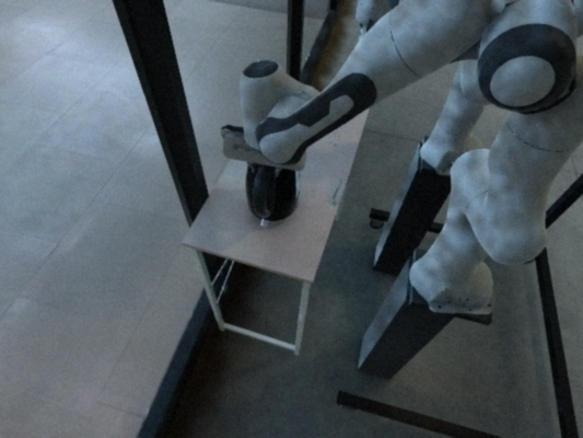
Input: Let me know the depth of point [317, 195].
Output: 1178 millimetres
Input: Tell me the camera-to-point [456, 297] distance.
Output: 918 millimetres
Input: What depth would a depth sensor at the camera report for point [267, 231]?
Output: 1089 millimetres
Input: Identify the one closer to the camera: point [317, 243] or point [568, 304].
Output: point [317, 243]
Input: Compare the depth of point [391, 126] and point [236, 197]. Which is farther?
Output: point [391, 126]
